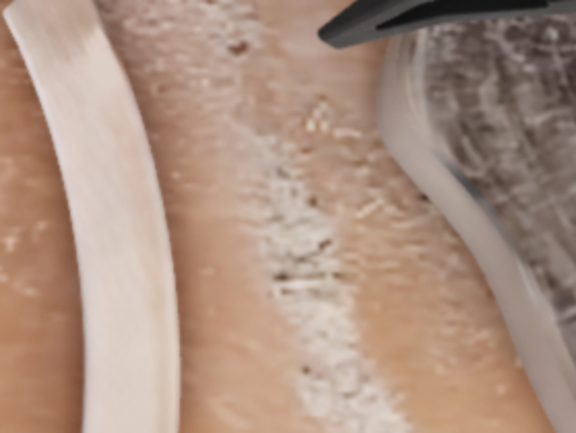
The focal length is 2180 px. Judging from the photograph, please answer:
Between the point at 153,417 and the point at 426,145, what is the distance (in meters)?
0.136

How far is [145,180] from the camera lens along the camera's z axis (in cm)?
77.6

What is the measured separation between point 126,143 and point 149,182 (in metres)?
0.016

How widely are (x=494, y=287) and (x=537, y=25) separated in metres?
0.099

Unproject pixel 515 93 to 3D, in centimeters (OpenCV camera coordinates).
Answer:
(7.7, -4.2, 74.4)

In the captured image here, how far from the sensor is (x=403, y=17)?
620 mm

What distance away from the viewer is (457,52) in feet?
2.446

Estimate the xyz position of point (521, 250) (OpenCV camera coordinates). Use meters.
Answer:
(0.078, 0.011, 0.736)

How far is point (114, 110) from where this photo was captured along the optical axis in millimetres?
779

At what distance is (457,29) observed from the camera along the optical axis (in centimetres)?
74.7

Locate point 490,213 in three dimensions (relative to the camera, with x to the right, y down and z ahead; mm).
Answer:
(68, -1, 738)

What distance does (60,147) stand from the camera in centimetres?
77.7

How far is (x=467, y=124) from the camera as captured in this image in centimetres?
74.2

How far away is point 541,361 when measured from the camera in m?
0.756

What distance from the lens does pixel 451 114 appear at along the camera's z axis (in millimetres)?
742

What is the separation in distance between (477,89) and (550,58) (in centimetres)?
2.7
